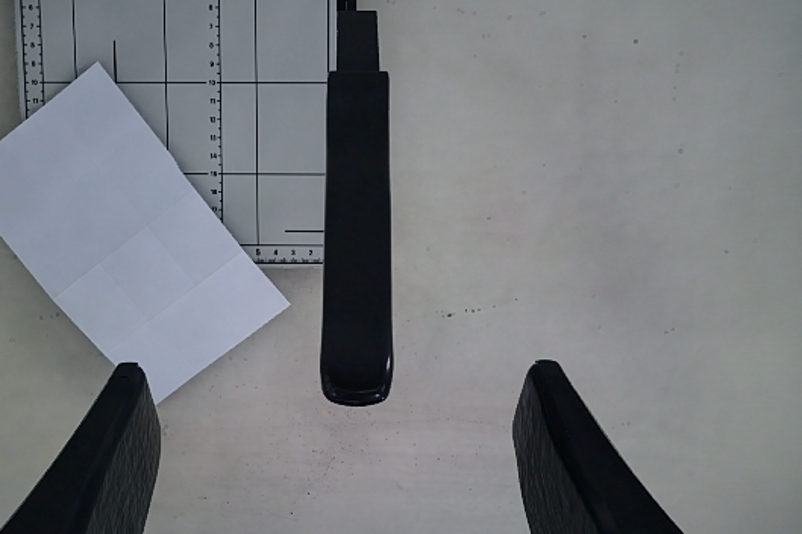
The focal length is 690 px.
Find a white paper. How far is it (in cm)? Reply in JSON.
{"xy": [82, 161], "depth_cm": 38.4}
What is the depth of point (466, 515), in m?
0.447
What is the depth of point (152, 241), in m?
0.388
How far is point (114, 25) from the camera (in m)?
0.377
